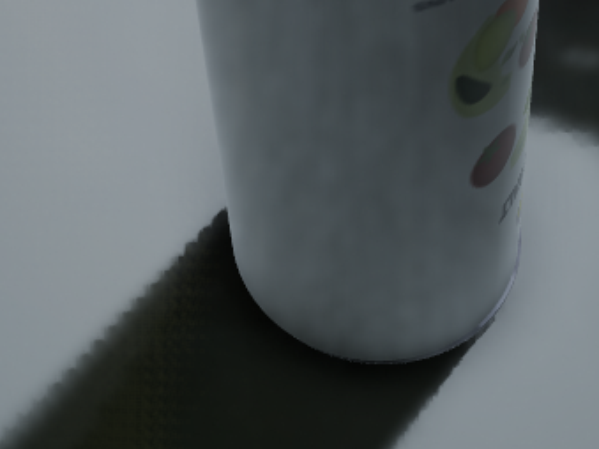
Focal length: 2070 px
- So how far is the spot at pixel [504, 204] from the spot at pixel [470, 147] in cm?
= 2.2
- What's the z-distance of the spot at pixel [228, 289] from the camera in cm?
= 28.9
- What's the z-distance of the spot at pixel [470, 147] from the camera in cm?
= 24.0
